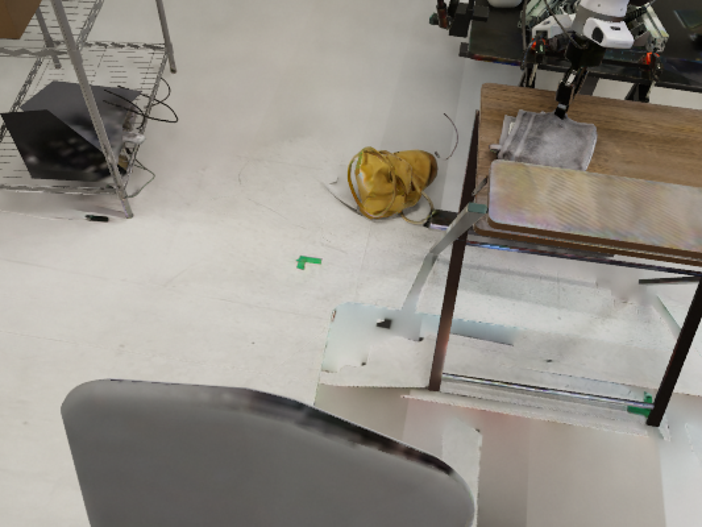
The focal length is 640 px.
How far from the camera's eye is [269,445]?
703 millimetres

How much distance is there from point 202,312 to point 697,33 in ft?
4.969

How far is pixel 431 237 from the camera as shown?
82.67 inches

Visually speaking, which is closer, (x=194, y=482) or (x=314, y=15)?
(x=194, y=482)

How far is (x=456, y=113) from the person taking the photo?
249.1cm

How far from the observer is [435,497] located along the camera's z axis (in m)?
0.653

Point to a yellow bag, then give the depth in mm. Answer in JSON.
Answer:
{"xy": [389, 189], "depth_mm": 2066}

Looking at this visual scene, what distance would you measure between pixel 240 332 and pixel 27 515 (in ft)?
2.249

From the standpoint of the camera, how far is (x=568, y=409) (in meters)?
1.747

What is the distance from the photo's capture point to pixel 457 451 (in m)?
1.660

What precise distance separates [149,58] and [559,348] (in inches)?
76.69

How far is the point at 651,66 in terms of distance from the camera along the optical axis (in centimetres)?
147.9

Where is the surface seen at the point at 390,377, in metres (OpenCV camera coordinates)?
(0.110, 0.316, 1.782)

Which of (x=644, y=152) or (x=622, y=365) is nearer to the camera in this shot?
(x=644, y=152)

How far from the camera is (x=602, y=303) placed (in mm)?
1967

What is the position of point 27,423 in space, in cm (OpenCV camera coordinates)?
(-83.7, 41.4, 165.6)

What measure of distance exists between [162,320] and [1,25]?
34.07 inches

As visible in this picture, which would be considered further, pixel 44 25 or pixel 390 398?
pixel 44 25
